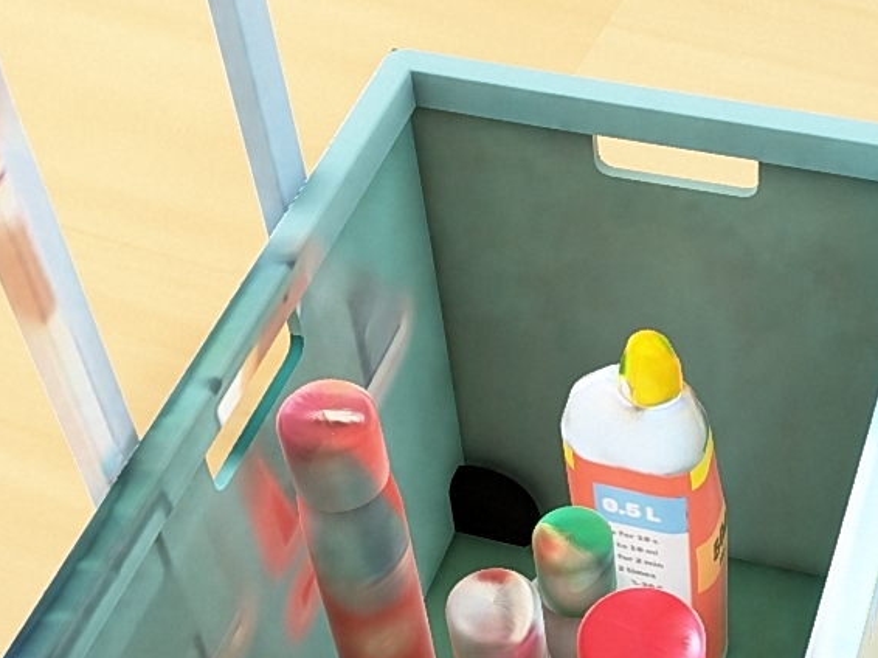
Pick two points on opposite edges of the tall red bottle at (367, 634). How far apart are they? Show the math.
Real size ≈ 4.5 cm
Opposite edges: (335, 643), (428, 619)
Apparent size = √((428 − 335)² + (643 − 619)²) = 96 px
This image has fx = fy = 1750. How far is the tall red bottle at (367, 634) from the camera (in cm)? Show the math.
Distance from the camera = focal length × real size ÷ apparent size = 1750 × 4.5 ÷ 96 = 82.0 cm
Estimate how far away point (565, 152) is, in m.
0.869
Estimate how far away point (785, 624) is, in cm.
103.4
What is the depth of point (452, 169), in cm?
90.1
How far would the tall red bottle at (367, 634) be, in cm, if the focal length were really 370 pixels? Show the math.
Distance from the camera = focal length × real size ÷ apparent size = 370 × 4.5 ÷ 96 = 17.3 cm
